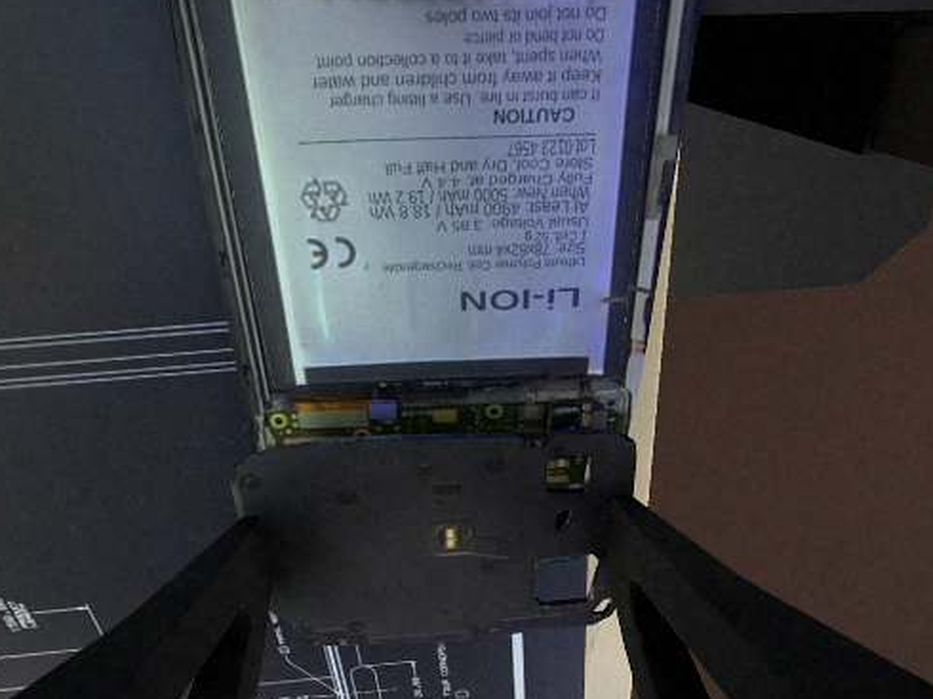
The physical width of the black cover plate comes out to 0.061 m.
From the viewpoint of this photo, the black cover plate is 0.105 m away.
